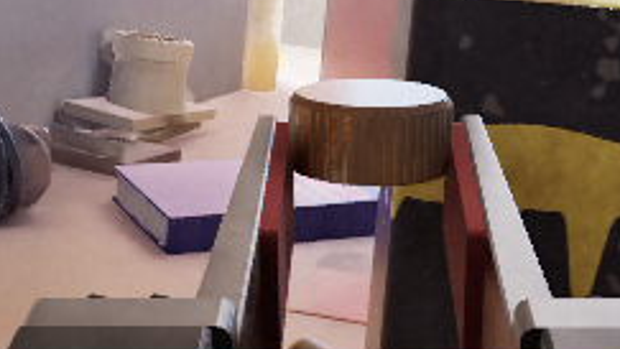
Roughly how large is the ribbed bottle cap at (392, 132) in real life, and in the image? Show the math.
Real size ≈ 2.9 cm
Edges: (288, 132), (451, 132)
Size in pixels = 451 − 288 = 163 px
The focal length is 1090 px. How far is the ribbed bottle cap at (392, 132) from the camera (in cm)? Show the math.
Depth = focal length × real size ÷ size in pixels = 1090 × 2.9 ÷ 163 = 19.4 cm
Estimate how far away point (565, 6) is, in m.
0.272
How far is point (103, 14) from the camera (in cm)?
109.9
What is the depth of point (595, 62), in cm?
27.4
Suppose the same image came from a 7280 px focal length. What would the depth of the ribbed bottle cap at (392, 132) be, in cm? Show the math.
Depth = focal length × real size ÷ size in pixels = 7280 × 2.9 ÷ 163 = 129.5 cm
